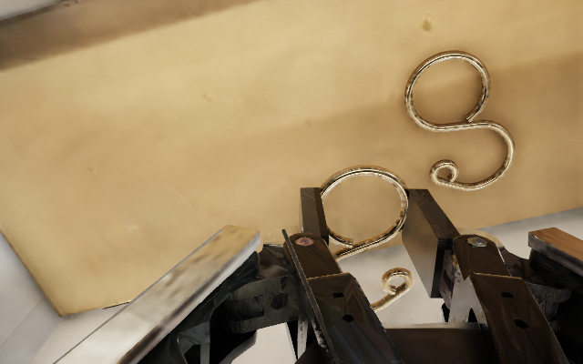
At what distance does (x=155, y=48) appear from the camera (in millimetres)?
188

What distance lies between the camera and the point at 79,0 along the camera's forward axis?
176 mm

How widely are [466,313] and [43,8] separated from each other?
0.181 m

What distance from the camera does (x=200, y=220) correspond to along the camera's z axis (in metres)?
0.231

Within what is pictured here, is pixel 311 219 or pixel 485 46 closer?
pixel 311 219

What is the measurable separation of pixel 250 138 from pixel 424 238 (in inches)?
3.74

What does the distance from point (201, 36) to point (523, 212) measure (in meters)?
0.174

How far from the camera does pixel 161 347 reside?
86 millimetres

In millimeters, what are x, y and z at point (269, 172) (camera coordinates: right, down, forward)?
(-10, -4, 217)

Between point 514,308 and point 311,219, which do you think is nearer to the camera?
point 514,308

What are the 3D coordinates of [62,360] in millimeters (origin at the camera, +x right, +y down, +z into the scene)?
(-38, 30, 77)

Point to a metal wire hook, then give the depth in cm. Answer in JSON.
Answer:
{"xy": [410, 82], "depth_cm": 19.3}

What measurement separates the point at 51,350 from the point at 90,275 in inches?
1.62

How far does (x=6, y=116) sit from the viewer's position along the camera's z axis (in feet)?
0.660

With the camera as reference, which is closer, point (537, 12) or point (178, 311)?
point (178, 311)

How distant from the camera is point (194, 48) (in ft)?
0.617

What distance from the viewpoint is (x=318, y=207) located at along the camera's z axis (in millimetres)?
149

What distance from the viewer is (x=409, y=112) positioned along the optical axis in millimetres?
200
